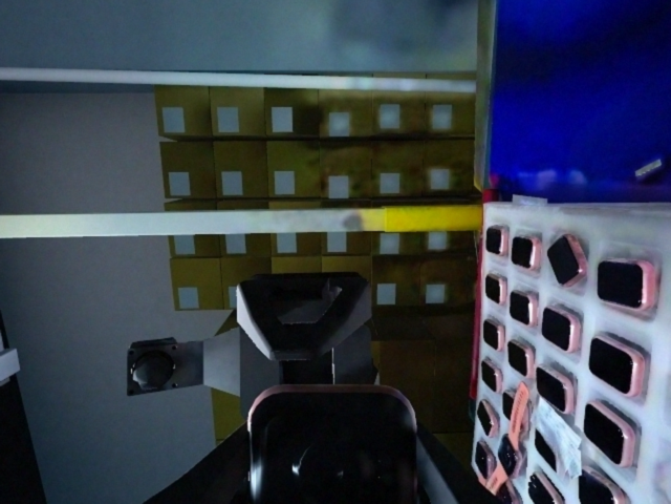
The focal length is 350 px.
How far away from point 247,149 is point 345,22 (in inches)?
26.39

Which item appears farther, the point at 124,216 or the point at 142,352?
the point at 124,216

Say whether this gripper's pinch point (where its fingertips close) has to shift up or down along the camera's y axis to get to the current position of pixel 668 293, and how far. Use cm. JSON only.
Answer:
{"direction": "up", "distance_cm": 2.7}

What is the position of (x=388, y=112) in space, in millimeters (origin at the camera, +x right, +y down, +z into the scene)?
(239, -626, 1566)

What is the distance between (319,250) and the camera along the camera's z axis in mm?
1670

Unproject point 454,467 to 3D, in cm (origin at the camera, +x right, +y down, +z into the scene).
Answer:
(2.5, 4.5, 7.3)

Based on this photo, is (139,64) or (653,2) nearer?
(653,2)

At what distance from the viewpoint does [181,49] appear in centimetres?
144.9

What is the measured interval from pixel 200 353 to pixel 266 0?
1638 millimetres

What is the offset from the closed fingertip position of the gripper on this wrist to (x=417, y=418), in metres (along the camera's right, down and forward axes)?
(0.364, 0.681, 1.436)

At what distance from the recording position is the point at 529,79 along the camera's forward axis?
450 mm

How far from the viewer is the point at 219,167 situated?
1.59 m

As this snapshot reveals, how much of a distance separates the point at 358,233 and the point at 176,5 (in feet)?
3.96

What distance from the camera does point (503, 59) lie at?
1.684 ft

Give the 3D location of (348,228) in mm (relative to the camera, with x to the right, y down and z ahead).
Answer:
(22, -39, 580)

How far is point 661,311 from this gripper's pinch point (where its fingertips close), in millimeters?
260

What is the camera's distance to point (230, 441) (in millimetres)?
83

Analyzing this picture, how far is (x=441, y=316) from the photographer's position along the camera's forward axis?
172.7 cm

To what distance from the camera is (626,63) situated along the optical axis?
307 mm

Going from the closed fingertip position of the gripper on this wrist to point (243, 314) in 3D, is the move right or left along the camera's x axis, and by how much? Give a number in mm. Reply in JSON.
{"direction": "left", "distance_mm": 41}

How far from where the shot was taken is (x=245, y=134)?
1.57 meters

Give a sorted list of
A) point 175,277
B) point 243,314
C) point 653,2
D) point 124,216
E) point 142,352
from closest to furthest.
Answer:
point 243,314 → point 142,352 → point 653,2 → point 124,216 → point 175,277

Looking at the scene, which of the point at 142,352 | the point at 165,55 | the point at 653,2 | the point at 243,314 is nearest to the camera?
the point at 243,314

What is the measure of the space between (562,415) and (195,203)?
157.1 centimetres

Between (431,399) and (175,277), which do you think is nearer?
(431,399)

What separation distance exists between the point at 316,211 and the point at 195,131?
1241mm

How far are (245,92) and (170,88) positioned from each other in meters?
0.33
